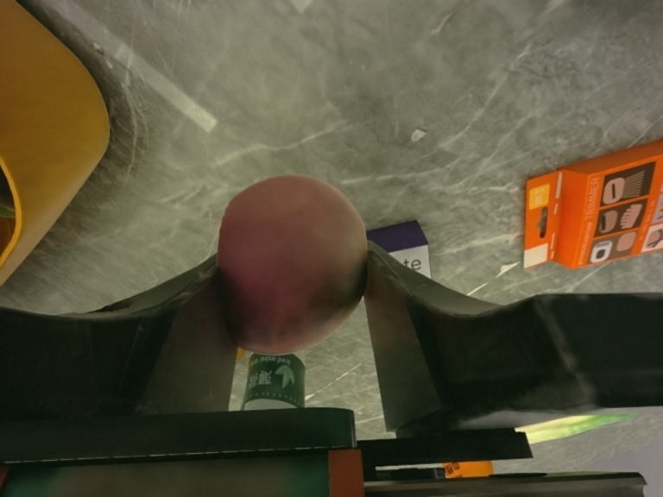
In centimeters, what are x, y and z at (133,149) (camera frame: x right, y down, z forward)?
(-15.0, -7.5, 24.8)

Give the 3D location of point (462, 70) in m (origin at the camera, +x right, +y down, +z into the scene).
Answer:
(0.092, -0.125, 0.231)

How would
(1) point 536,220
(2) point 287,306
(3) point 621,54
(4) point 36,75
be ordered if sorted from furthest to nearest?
(1) point 536,220 → (3) point 621,54 → (4) point 36,75 → (2) point 287,306

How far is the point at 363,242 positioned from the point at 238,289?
0.05 m

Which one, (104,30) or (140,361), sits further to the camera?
(104,30)

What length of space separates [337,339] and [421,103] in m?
0.27

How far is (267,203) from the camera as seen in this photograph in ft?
0.39

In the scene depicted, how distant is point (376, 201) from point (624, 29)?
0.664 ft

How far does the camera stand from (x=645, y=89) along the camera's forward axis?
0.25 metres

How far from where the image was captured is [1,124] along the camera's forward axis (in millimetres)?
133

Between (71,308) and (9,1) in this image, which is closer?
(9,1)

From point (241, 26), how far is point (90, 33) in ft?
0.31

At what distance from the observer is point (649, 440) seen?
59.7 cm

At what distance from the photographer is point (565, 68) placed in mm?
234

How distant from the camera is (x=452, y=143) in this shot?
0.854 feet

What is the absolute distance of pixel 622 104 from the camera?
25.1cm

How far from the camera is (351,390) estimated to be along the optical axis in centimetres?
44.7
